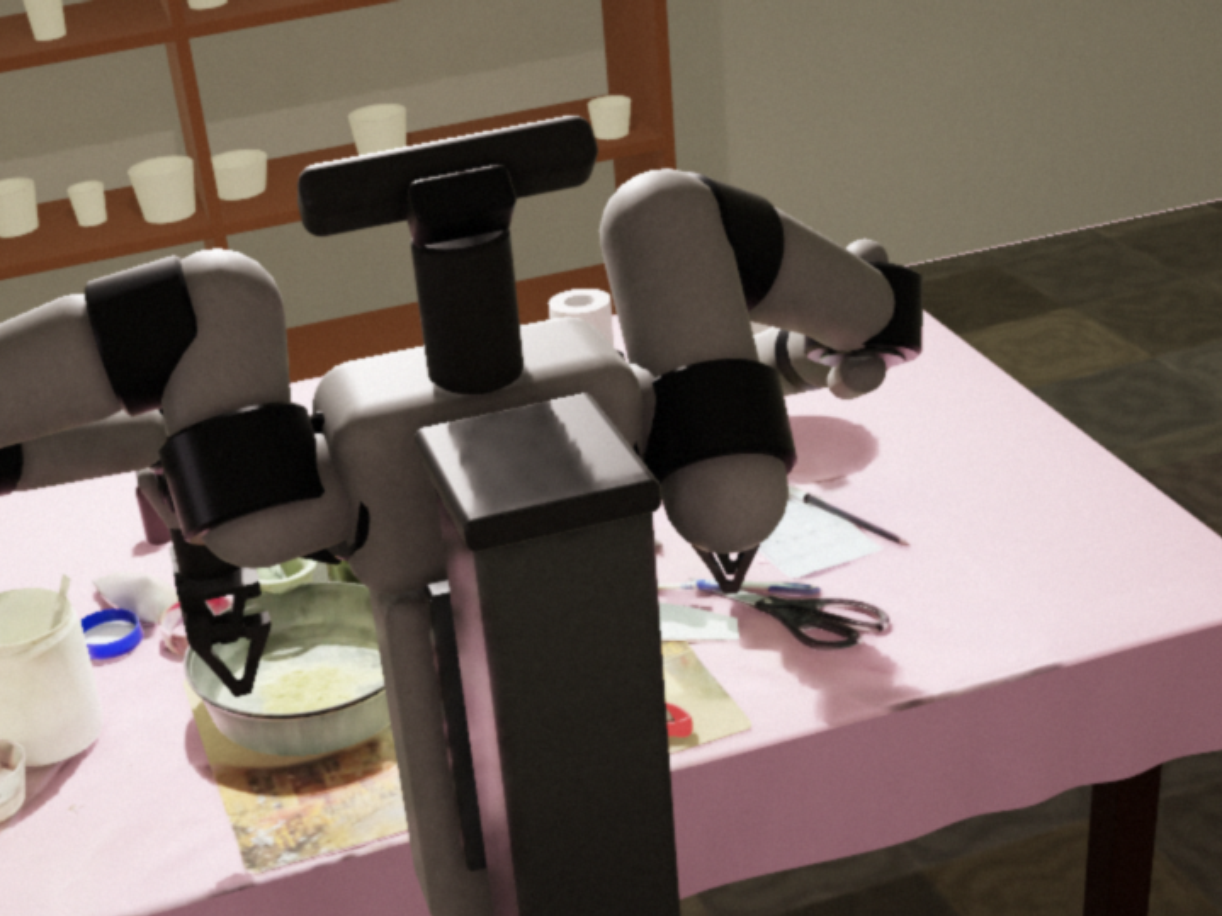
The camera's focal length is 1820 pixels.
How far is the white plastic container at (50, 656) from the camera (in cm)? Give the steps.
Real size ≈ 17.3 cm
Edge pixels: (7, 591), (49, 762)
Size in the image = √((49 − 7)² + (762 − 591)²) = 176 px
Depth = focal length × real size / size in the image = 1820 × 17.3 / 176 = 178.9 cm
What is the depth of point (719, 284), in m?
1.150
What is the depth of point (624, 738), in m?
1.053
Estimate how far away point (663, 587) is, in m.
1.854
